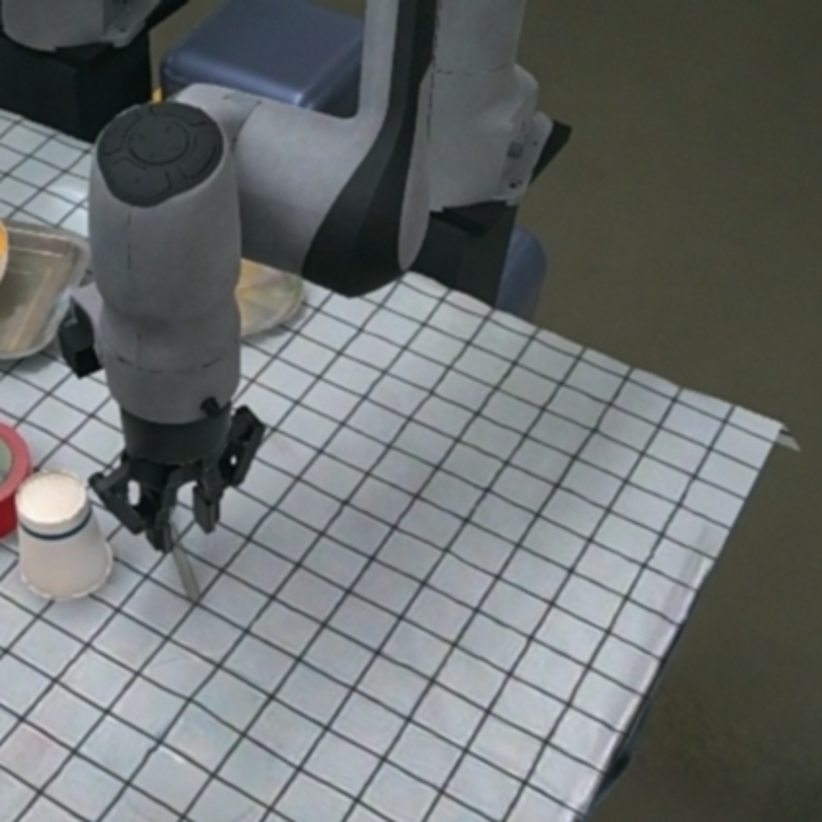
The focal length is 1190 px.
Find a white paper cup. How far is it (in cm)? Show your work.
Location: (67, 548)
Edge pixels: (62, 470), (66, 600)
Size in pixels = √((66 - 62)² + (600 - 470)²) = 130 px
Real size ≈ 10.1 cm
Depth = focal length · real size / size in pixels = 1190 · 10.1 / 130 = 92.5 cm
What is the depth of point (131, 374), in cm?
72.3
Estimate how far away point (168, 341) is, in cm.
69.8
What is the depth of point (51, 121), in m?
1.419
